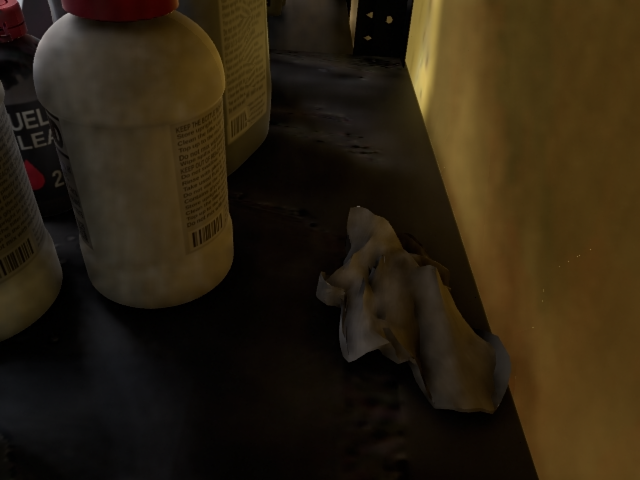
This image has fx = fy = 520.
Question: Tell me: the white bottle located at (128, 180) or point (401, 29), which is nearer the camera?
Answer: white bottle located at (128, 180)

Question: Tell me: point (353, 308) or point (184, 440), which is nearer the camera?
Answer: point (184, 440)

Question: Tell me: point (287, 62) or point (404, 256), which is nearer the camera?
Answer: point (404, 256)

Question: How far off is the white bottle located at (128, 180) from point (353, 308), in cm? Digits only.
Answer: 11.6

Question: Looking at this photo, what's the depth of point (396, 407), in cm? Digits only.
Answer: 23.0

